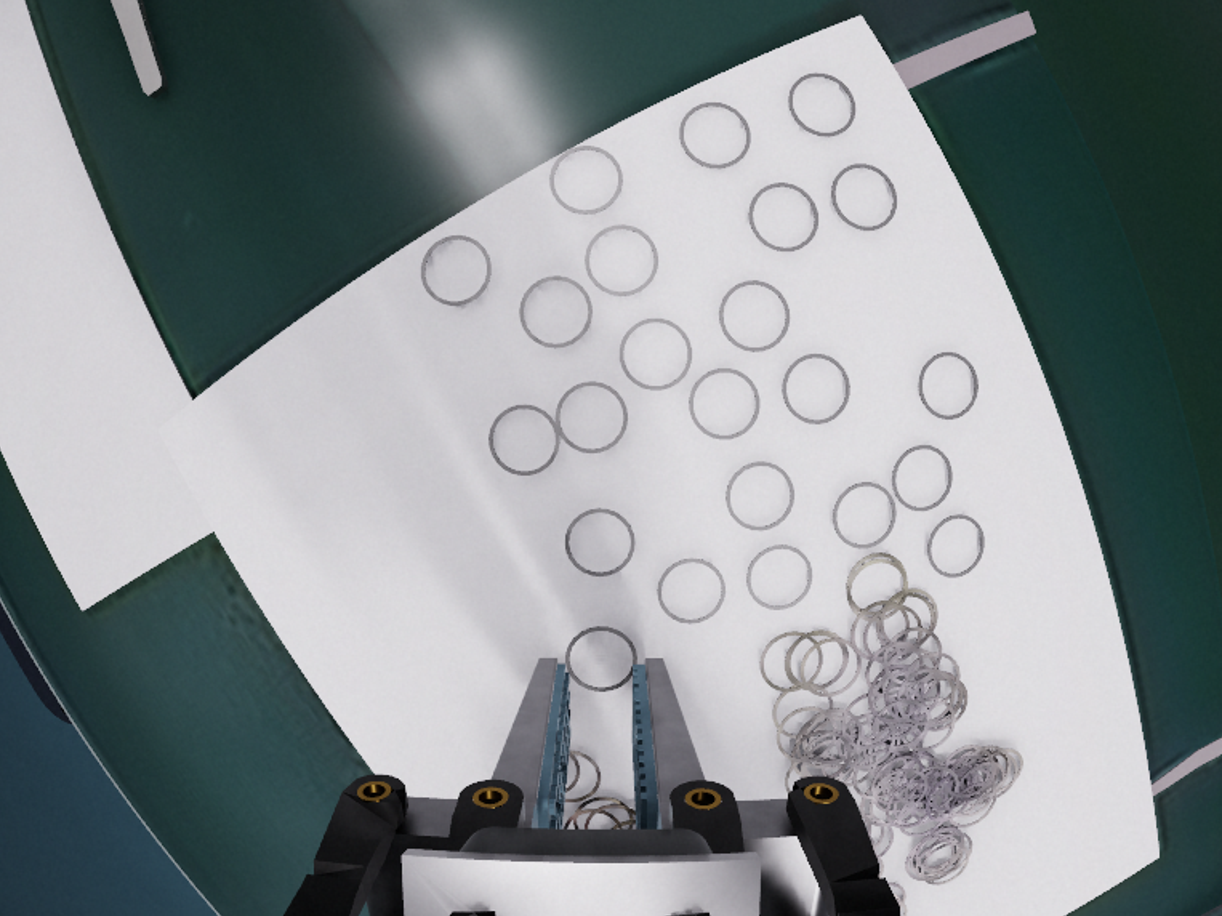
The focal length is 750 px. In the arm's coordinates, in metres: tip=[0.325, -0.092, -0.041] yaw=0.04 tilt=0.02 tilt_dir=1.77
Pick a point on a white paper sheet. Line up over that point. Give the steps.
White paper sheet: pixel (361, 516)
Where the gripper would land: (602, 678)
Error right in the picture: about -0.063 m
Error up in the picture: about 0.046 m
Picture right, in the arm's axes = (cos(yaw), sin(yaw)) = (cos(0.04), sin(0.04)) = (0.999, 0.040)
Picture up, in the arm's axes = (-sin(yaw), cos(yaw)) = (-0.040, 0.999)
Move = error right * picture right + error up * picture up = -0.063 * (0.999, 0.040) + 0.046 * (-0.040, 0.999) = (-0.065, 0.043) m
Target = tip + move = (0.325, -0.092) + (-0.065, 0.043) = (0.260, -0.049) m
Distance to move = sqrt((-0.065)^2 + 0.043^2) = 0.078 m
Lined up already (within 0.02 m)? 0.078 >= 0.02, so no
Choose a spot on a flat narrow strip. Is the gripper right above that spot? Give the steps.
Flat narrow strip: pixel (910, 76)
Where the gripper would land: (602, 678)
Error right in the picture: about 0.082 m
Error up in the picture: about 0.166 m
Picture right, in the arm's axes = (cos(yaw), sin(yaw)) = (cos(0.04), sin(0.04)) = (0.999, 0.040)
Picture up, in the arm's axes = (-sin(yaw), cos(yaw)) = (-0.040, 0.999)
Move = error right * picture right + error up * picture up = 0.082 * (0.999, 0.040) + 0.166 * (-0.040, 0.999) = (0.075, 0.169) m
Target = tip + move = (0.325, -0.092) + (0.075, 0.169) = (0.400, 0.077) m
Distance to move = sqrt(0.075^2 + 0.169^2) = 0.185 m
Lined up (within 0.02 m)? 0.185 >= 0.02, so no
